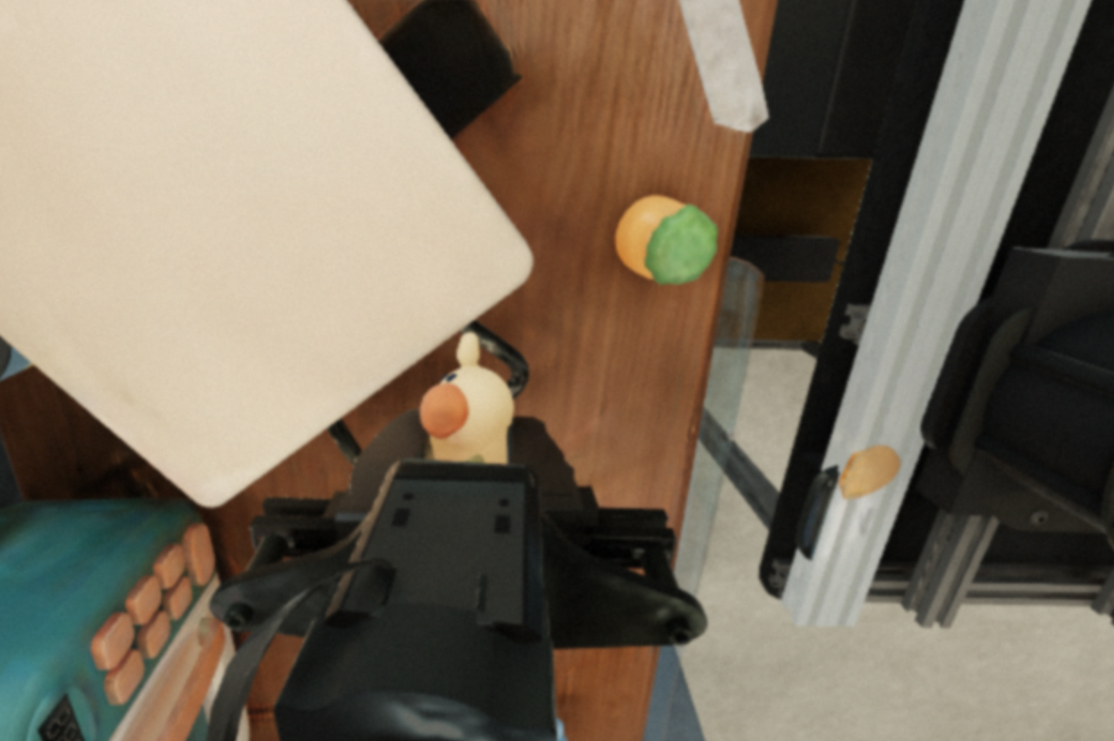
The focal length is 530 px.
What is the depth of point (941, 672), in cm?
128.8
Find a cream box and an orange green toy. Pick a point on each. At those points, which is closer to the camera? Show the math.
Cream box: pixel (151, 81), depth ~ 14.1 cm
Orange green toy: pixel (665, 228), depth ~ 21.6 cm
Compare the depths: 14.1 < 21.6
Answer: cream box
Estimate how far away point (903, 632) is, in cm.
124.1
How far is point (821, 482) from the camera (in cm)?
30.0
